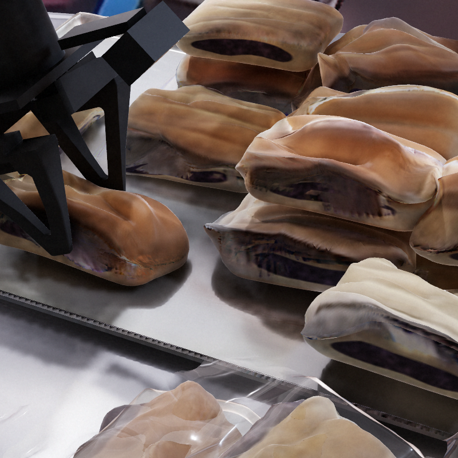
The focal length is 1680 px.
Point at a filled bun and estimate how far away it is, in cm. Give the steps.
Position in the image: (316, 180)
Endpoints: (247, 147), (438, 189)
Span in the image = √((438 - 247)² + (189 - 147)²) = 196 px
Real span ≈ 11.0 cm
Distance from the camera = focal length × real span / span in the image = 1680 × 11.0 / 196 = 94.3 cm
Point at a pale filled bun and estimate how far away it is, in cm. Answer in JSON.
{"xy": [393, 331], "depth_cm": 84.2}
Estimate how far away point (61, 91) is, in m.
0.937
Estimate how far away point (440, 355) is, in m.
0.833
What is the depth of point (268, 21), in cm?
109.5
